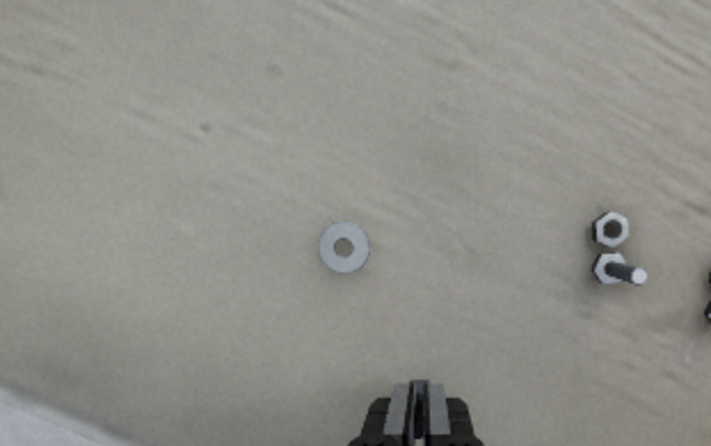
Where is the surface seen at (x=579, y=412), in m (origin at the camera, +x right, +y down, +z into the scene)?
(0.096, 0.080, 0.157)

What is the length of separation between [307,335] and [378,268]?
40 millimetres

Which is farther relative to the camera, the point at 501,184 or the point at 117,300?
the point at 117,300

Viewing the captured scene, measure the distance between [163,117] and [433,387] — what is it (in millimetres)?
142

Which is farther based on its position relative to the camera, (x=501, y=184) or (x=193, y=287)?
(x=193, y=287)

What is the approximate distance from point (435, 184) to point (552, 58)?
62 millimetres

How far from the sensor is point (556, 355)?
0.520ft

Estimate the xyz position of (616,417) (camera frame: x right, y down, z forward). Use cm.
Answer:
(11.1, 8.2, 15.4)

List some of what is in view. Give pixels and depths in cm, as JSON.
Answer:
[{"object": "loose washer", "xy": [357, 252], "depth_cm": 17.1}]

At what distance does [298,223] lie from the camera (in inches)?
6.99

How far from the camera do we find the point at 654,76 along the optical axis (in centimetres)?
15.3

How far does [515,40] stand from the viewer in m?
0.163

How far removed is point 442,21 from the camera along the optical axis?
168 mm

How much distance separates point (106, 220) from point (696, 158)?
0.753 ft

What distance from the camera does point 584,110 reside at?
15.8 cm

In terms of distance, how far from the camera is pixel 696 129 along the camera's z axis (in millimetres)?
150

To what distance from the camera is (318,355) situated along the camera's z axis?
17.6cm
